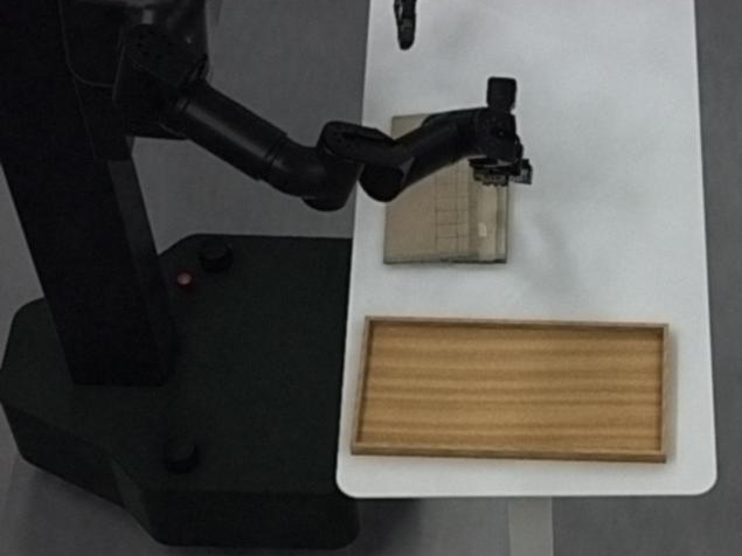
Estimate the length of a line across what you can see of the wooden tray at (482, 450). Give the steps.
Physical size ≈ 49.2 cm
Opposite edges: (349, 447), (661, 455)
Size in pixels = √((661 - 349)² + (455 - 447)²) = 312 px
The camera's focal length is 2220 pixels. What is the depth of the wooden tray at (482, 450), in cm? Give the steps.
Distance from the camera = focal length × physical size / size in pixels = 2220 × 49.2 / 312 = 350.1 cm
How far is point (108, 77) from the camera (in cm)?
339.7
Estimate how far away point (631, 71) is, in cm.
400.1
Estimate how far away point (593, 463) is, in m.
3.509
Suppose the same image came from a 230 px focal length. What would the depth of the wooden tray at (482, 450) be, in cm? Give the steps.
Distance from the camera = focal length × physical size / size in pixels = 230 × 49.2 / 312 = 36.3 cm
